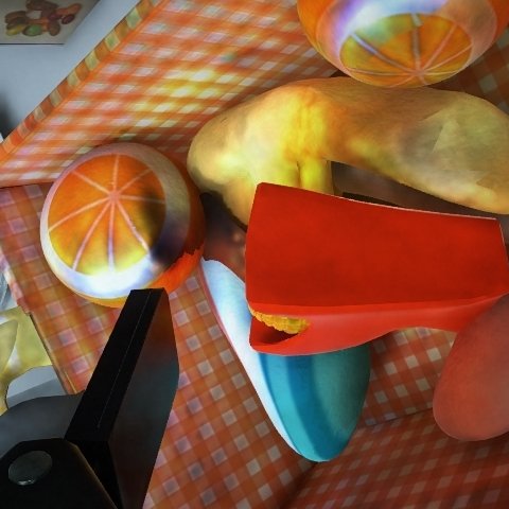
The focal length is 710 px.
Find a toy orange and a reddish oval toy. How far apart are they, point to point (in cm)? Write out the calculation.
Toy orange: pixel (134, 233), depth ≈ 22.9 cm
Reddish oval toy: pixel (505, 387), depth ≈ 20.1 cm
Difference across the image ≈ 12.2 cm
Depth difference = 22.9 − 20.1 = 2.8 cm
Straight-line distance = √(difference across the image² + depth difference²) = √(12.2² + 2.8²) = 12.5 cm
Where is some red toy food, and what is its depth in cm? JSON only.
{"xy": [382, 286], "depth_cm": 17.6}
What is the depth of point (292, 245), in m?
0.176
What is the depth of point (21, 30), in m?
0.317
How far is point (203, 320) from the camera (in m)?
0.285
